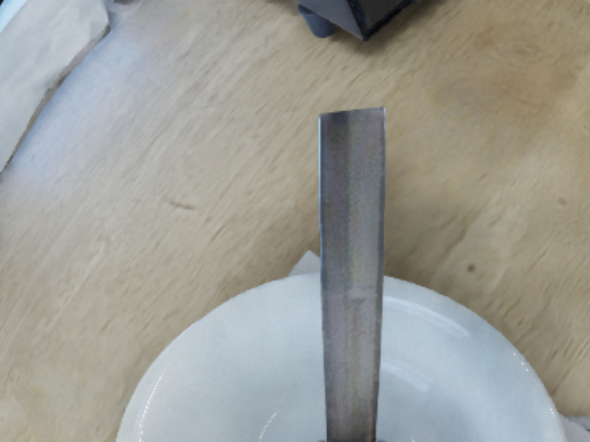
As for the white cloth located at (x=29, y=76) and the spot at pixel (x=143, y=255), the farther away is the white cloth located at (x=29, y=76).
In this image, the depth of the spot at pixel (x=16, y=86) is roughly 10.8 inches.
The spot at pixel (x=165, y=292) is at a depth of 7.8 inches.
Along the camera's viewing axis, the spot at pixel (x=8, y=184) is 10.3 inches out.
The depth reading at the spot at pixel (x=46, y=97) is 10.7 inches.
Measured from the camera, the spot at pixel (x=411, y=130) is 7.4 inches away.
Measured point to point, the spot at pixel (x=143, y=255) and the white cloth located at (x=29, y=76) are 7.0 inches apart.
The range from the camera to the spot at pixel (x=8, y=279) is 9.3 inches.
